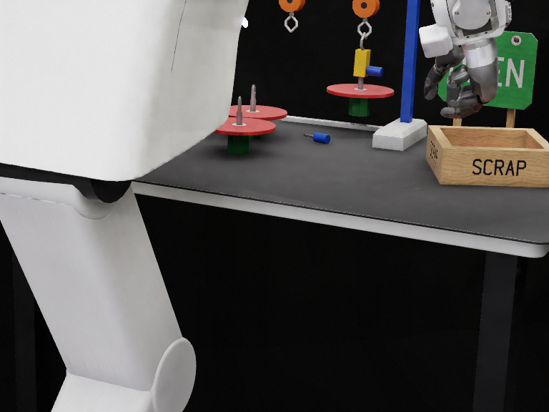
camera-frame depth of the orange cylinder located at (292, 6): 2.09 meters
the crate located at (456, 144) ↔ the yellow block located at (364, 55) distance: 0.27 meters
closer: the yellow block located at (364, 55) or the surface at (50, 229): the surface at (50, 229)
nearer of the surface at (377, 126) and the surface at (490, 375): the surface at (490, 375)
